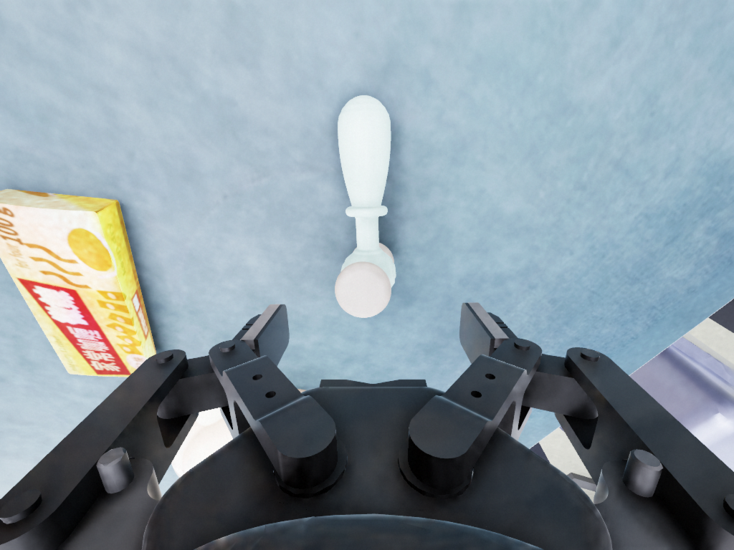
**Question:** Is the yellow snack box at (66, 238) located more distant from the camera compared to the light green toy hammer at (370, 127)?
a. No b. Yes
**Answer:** b

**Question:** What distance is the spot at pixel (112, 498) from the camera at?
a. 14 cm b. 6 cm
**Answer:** b

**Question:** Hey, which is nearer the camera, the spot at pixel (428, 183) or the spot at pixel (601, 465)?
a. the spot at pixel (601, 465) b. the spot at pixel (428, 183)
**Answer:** a

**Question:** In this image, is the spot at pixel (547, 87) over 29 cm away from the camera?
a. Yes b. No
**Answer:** b

